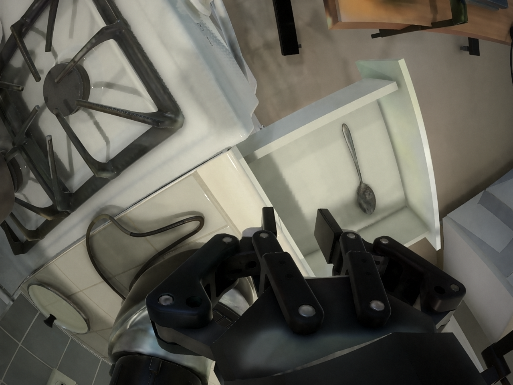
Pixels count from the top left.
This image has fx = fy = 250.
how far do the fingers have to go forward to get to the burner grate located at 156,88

I'd say 94 millimeters.

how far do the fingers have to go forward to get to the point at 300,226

I'd say 301 millimeters.

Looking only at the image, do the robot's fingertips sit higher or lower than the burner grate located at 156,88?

In the image, the robot's fingertips appear lower than the burner grate located at 156,88.

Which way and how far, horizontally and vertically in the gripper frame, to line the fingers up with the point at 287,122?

It's 26 millimeters right and 47 millimeters up in the gripper's frame.

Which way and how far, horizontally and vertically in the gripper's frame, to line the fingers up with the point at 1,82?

The alignment correction needed for the point at 1,82 in gripper coordinates is 358 millimeters left and 149 millimeters up.

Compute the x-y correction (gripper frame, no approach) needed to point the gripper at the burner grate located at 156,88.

Shift 125 millimeters left and 97 millimeters up.

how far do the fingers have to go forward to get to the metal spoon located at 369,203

I'd say 284 millimeters.

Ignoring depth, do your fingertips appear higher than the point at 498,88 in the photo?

No.

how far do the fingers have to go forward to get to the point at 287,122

I'd say 236 millimeters.

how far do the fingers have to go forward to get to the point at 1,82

I'd say 72 millimeters.

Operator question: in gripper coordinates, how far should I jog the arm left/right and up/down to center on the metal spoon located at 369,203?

You'd move 209 millimeters right and 112 millimeters down.

